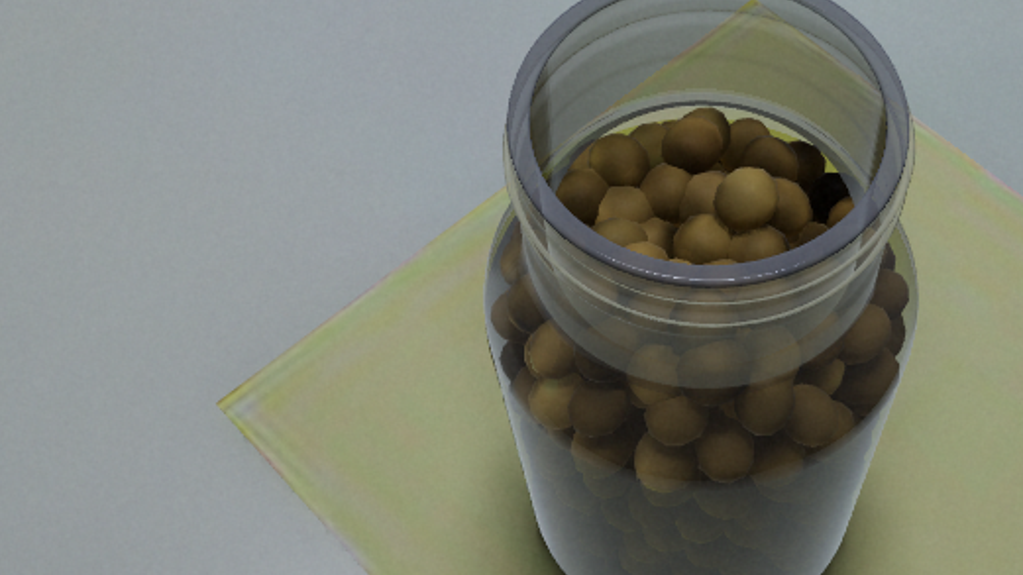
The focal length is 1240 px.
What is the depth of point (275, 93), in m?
0.221
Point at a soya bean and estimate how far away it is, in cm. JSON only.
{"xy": [666, 183], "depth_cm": 13.0}
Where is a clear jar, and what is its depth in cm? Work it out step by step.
Position in the image: (731, 477)
Endpoints: (483, 299), (918, 299)
Size in the image = 918 − 483 = 435 px
True size ≈ 4.5 cm
Distance = focal length × true size ÷ size in the image = 1240 × 4.5 ÷ 435 = 12.8 cm
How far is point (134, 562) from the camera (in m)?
0.180
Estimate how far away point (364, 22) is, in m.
0.229
